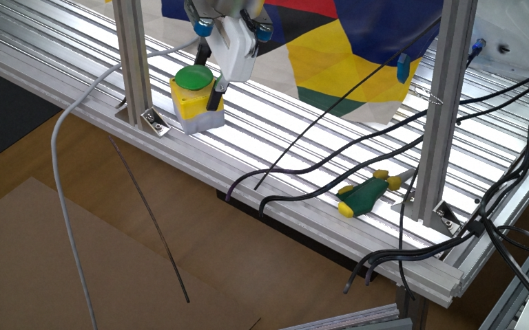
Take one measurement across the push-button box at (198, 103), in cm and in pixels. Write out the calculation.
Real size ≈ 10.8 cm
Edges: (188, 65), (205, 130)
Size in the image = √((205 − 188)² + (130 − 65)²) = 67 px
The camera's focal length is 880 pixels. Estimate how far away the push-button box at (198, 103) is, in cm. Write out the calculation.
Depth = focal length × real size / size in the image = 880 × 10.8 / 67 = 141.9 cm
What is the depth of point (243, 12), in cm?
126.0
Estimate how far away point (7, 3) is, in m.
1.700
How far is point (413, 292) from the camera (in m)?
1.255
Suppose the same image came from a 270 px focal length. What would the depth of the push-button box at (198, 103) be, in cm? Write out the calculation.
Depth = focal length × real size / size in the image = 270 × 10.8 / 67 = 43.5 cm
